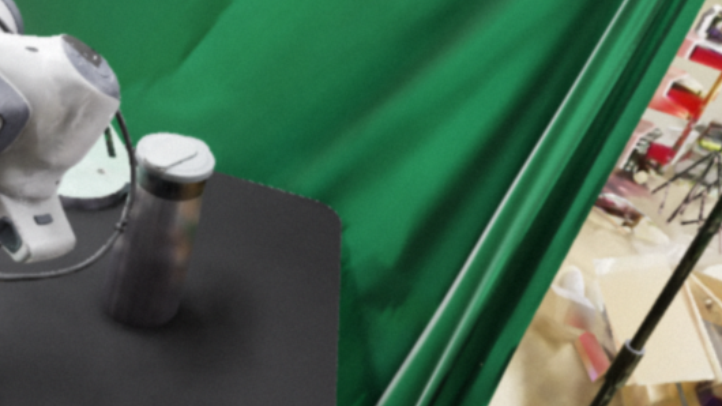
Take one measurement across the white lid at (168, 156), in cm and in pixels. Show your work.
Physical span ≈ 8.5 cm
Edge pixels: (136, 149), (213, 166)
Span in the image = √((213 - 136)² + (166 - 149)²) = 79 px
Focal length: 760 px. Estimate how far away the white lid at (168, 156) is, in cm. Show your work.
Distance from the camera = focal length × physical span / span in the image = 760 × 8.5 / 79 = 81.8 cm
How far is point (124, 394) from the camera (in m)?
0.862
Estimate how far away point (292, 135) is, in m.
1.302
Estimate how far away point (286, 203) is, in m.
1.303
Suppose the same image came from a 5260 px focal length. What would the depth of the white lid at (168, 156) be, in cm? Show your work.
Distance from the camera = focal length × physical span / span in the image = 5260 × 8.5 / 79 = 565.9 cm
